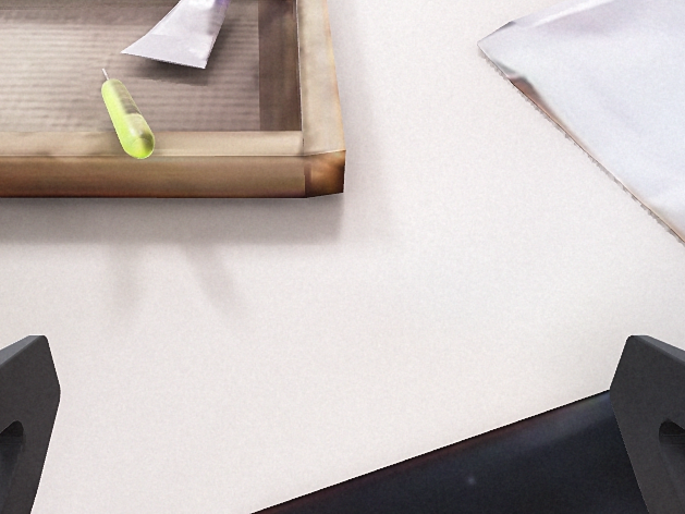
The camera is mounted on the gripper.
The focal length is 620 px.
gripper line to the spot at [264, 485], vertical (wrist cam): 63 millimeters down
left-right and up-down from the gripper axis to the spot at [365, 439]: 12 millimeters to the right; 58 millimeters down
the spot at [384, 513] offset from gripper (L/R): 15 millimeters to the right
